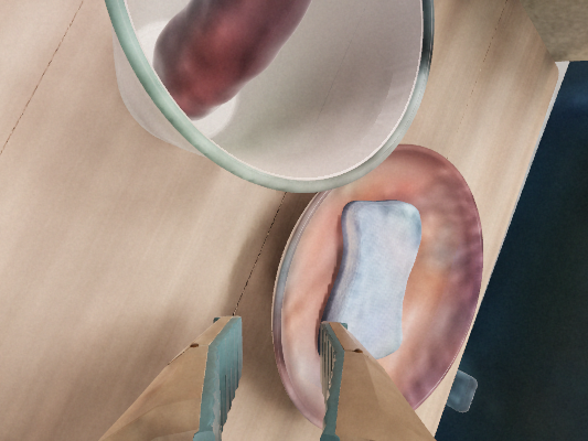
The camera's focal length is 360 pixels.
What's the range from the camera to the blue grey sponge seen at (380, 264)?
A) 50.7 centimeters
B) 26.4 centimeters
B

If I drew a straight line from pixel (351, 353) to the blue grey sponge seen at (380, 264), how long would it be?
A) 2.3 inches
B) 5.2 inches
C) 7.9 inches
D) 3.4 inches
B

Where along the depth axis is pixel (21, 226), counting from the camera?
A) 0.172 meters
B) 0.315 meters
A

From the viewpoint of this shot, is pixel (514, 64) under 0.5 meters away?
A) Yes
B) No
A

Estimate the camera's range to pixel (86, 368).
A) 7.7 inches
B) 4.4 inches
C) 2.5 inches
A

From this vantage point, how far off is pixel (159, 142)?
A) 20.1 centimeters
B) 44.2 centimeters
A

